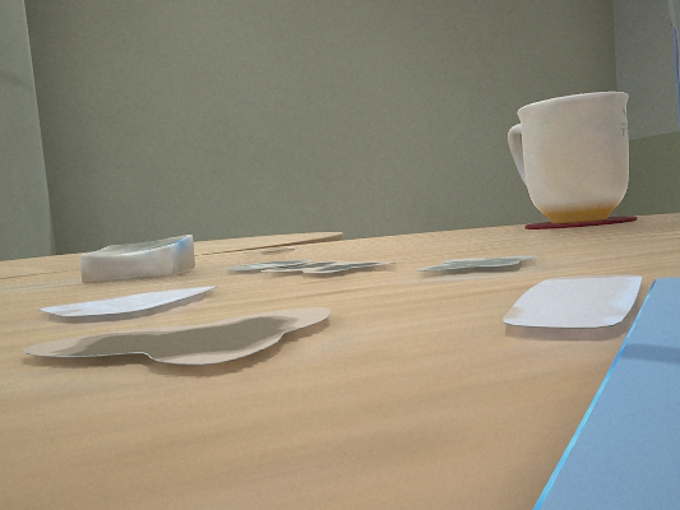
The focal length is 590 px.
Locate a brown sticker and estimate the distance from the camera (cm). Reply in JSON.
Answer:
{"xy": [235, 330], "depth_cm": 14.3}

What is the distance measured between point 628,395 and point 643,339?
2.7 centimetres

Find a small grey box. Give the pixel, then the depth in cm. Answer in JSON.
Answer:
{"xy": [126, 263], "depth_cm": 37.5}

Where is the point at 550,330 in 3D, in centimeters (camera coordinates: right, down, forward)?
(4.4, 1.6, 12.1)

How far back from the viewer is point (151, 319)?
0.195 m

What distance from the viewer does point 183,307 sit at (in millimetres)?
217

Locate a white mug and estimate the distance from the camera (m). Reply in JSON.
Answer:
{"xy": [592, 181], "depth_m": 0.481}

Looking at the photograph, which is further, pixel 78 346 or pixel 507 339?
pixel 78 346

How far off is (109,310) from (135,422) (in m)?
0.131

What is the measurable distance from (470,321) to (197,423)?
75 millimetres

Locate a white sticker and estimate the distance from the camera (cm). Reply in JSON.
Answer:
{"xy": [605, 301], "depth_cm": 13.4}

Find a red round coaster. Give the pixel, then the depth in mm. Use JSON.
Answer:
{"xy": [592, 222], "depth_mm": 480}

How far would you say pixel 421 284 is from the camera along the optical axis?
21.5cm

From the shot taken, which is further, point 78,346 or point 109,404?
point 78,346

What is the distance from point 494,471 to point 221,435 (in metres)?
0.037

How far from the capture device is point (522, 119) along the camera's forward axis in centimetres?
52.0

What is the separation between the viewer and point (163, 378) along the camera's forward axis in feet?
0.374

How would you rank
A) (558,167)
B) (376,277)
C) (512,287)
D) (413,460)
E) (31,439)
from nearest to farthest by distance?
(413,460)
(31,439)
(512,287)
(376,277)
(558,167)

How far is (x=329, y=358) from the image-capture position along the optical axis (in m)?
0.116

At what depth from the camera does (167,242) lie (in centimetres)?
40.0

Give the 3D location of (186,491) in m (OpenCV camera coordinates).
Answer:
(-0.016, 0.025, 0.063)

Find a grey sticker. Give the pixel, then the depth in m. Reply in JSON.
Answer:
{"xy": [445, 265], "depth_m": 0.251}

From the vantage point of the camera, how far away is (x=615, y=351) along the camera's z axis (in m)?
0.101
